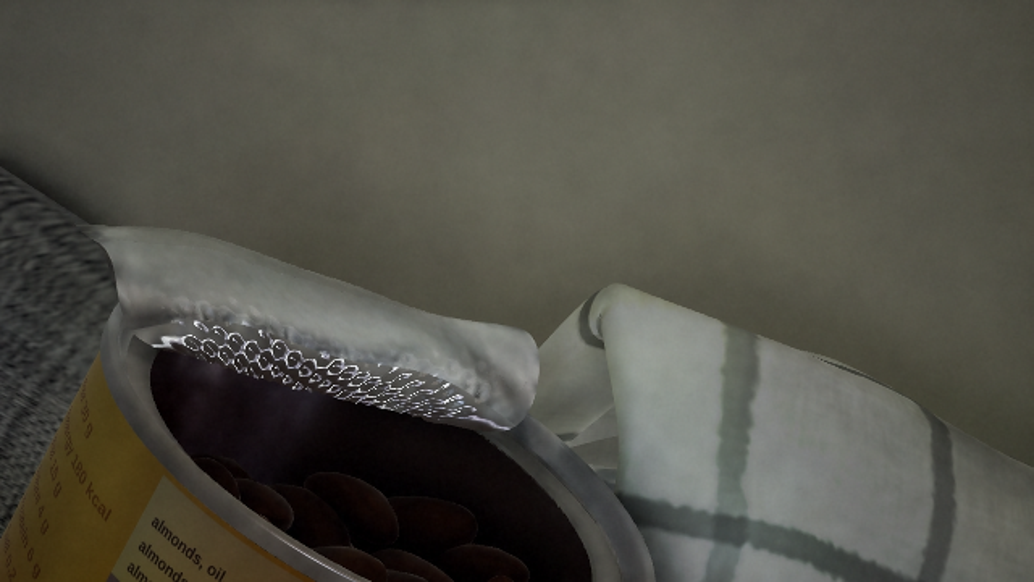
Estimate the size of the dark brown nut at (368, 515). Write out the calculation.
Actual size: about 1.5 cm
Edges: (324, 472), (395, 541)
Apparent size = sqrt((395 - 324)^2 + (541 - 472)^2) = 99 px
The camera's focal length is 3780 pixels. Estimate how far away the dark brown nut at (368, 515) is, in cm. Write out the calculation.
Depth = focal length * actual size / apparent size = 3780 * 1.5 / 99 = 57.3 cm
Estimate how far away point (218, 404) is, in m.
0.57
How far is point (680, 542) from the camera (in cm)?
55.7
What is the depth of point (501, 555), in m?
0.55
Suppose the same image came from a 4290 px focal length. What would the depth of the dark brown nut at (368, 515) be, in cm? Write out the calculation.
Depth = focal length * actual size / apparent size = 4290 * 1.5 / 99 = 65.0 cm
